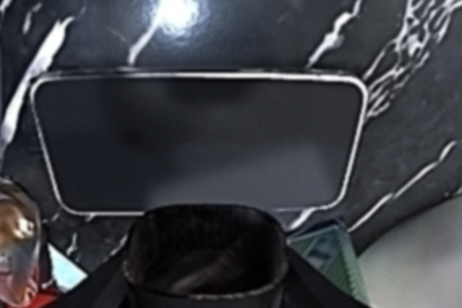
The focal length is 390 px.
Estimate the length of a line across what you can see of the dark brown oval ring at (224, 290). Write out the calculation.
Physical size: about 4.1 cm
Edges: (123, 271), (286, 271)
Size in the image = 286 - 123 = 163 px
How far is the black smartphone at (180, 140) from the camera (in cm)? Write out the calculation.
Physical size: about 14.2 cm
Edges: (40, 140), (358, 140)
Size in the image = 358 - 40 = 318 px
Distance from the camera = focal length * physical size / size in the image = 390 * 14.2 / 318 = 17.4 cm
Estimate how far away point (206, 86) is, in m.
0.150
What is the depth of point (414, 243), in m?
0.186
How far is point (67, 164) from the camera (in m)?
0.173
